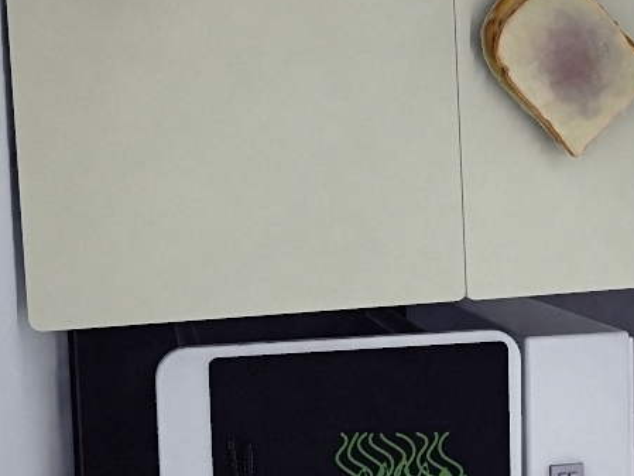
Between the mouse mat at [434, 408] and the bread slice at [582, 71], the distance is 0.423 metres.
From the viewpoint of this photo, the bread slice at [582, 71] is 1.057 metres away.
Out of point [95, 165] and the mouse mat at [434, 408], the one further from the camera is the mouse mat at [434, 408].
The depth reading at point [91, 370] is 1.804 metres.
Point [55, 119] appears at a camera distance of 1.026 metres.
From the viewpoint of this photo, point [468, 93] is 1.083 metres away.
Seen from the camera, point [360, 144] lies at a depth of 1.070 metres.
